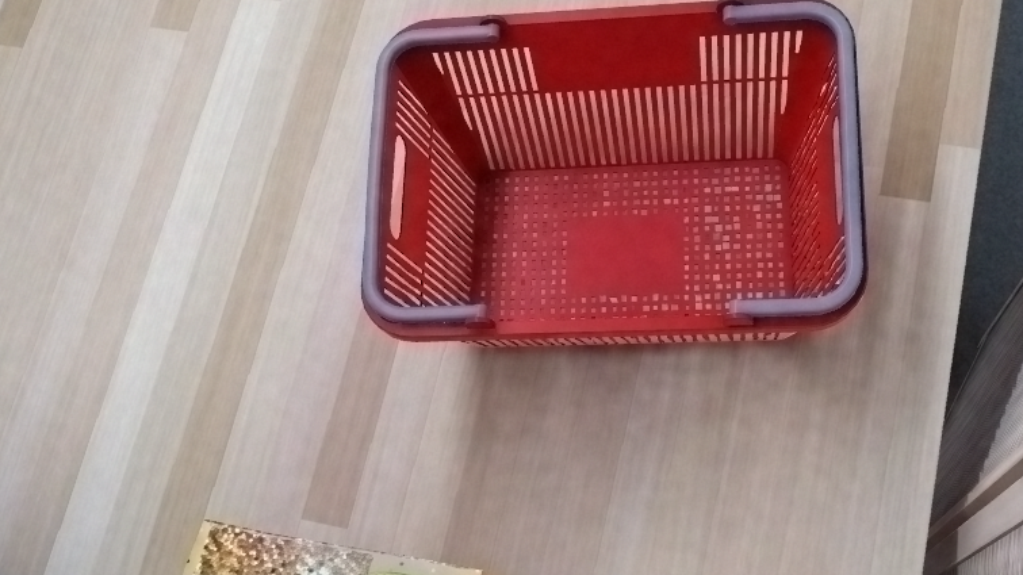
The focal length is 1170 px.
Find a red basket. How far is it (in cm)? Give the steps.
Location: (608, 39)
Edges: (366, 178), (863, 165)
Size in the image = sqrt((863 - 366)**2 + (178 - 165)**2) = 497 px
True size ~ 27.7 cm
Depth = focal length * true size / size in the image = 1170 * 27.7 / 497 = 65.2 cm
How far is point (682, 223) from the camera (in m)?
0.790
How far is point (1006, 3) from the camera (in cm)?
165.9
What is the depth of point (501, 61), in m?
0.722
